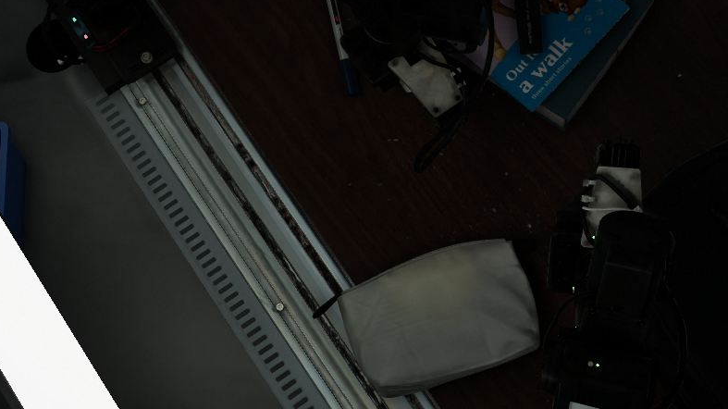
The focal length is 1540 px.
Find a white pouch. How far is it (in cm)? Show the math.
Pixel: (435, 329)
Endpoints: (417, 257), (458, 378)
Size in pixels = sqrt((458 - 417)**2 + (378 - 257)**2) = 128 px
Physical size ~ 12.9 cm
Depth = focal length * physical size / size in pixels = 1540 * 12.9 / 128 = 155.2 cm
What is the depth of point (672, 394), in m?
1.190
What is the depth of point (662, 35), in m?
1.661
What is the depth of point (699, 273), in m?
1.498
